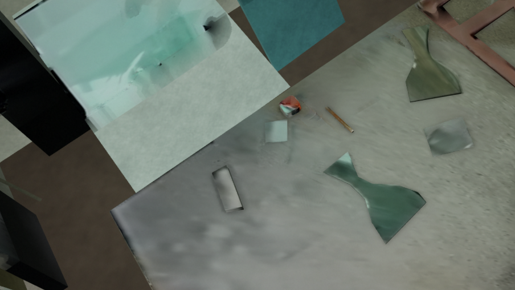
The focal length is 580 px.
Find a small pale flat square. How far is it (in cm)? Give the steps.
Position in the image: (274, 134)
Endpoints: (265, 131), (287, 130)
Apparent span = √((287 − 265)² + (131 − 130)²) = 22 px
True span ≈ 8.0 cm
Depth = focal length × true span / apparent span = 580 × 8.0 / 22 = 210.9 cm
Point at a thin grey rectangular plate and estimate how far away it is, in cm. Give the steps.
Position in the image: (457, 134)
Endpoints: (428, 144), (468, 131)
Apparent span = √((468 − 428)² + (144 − 131)²) = 42 px
True span ≈ 13.6 cm
Depth = focal length × true span / apparent span = 580 × 13.6 / 42 = 187.8 cm
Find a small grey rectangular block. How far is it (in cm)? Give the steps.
Position in the image: (227, 198)
Endpoints: (219, 168), (235, 211)
Apparent span = √((235 − 219)² + (211 − 168)²) = 46 px
True span ≈ 16.5 cm
Depth = focal length × true span / apparent span = 580 × 16.5 / 46 = 208.0 cm
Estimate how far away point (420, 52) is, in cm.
208.9
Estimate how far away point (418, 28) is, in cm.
214.1
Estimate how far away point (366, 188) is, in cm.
187.8
